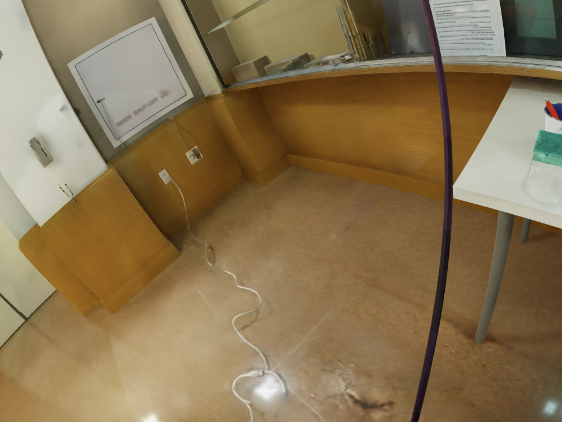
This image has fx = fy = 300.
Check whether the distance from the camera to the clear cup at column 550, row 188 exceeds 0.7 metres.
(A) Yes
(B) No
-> B
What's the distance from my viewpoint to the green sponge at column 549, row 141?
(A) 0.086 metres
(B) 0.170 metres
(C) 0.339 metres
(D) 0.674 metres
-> C
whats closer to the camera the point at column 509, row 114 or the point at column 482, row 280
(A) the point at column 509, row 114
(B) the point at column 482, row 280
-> A
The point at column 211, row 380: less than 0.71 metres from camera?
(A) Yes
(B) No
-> B
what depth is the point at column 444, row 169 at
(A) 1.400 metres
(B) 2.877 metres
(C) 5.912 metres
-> A
